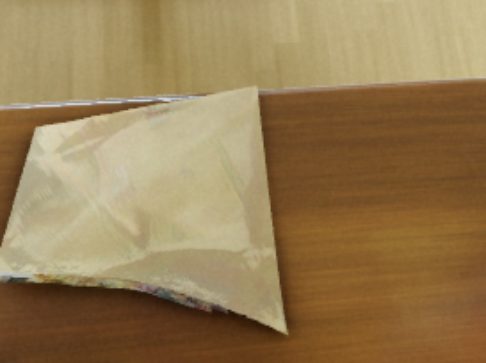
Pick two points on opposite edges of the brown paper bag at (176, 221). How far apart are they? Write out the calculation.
True size ~ 17.6 cm
Edges: (2, 243), (270, 210)
Size in the image = sqrt((270 - 2)**2 + (243 - 210)**2) = 270 px
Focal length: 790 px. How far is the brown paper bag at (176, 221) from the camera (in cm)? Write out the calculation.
Depth = focal length * true size / size in the image = 790 * 17.6 / 270 = 51.5 cm
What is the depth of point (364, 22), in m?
1.845
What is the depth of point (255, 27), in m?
1.793
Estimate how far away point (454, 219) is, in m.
0.588
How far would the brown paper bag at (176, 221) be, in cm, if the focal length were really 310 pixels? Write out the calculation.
Depth = focal length * true size / size in the image = 310 * 17.6 / 270 = 20.2 cm
